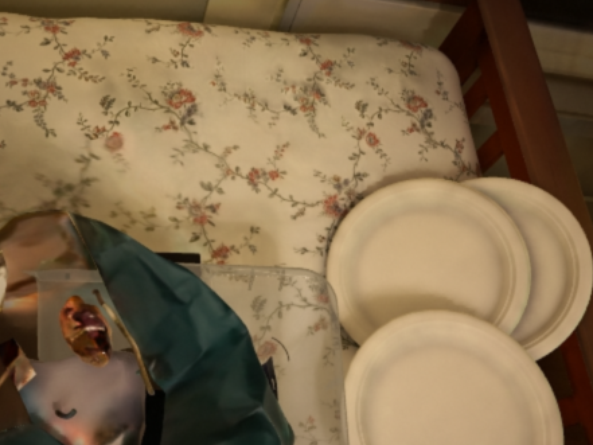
<question>Which is the more distant of the teal bag at x=233, y=410 and pixel x=414, y=273?
a) the teal bag at x=233, y=410 b) pixel x=414, y=273</question>
<answer>b) pixel x=414, y=273</answer>
<question>Give the depth of pixel x=250, y=70 relative to the camera.
a) 67.6 centimetres b) 108.0 centimetres</question>
<answer>b) 108.0 centimetres</answer>
<question>What's the depth to pixel x=449, y=88?
a) 236.5 centimetres b) 118.2 centimetres c) 59.0 centimetres</question>
<answer>b) 118.2 centimetres</answer>
<question>Range to pixel x=58, y=32?
a) 238.3 centimetres b) 155.9 centimetres c) 102.0 centimetres d) 364.3 centimetres</question>
<answer>c) 102.0 centimetres</answer>
<question>depth of pixel x=369, y=128
a) 215.6 centimetres b) 109.2 centimetres</question>
<answer>b) 109.2 centimetres</answer>
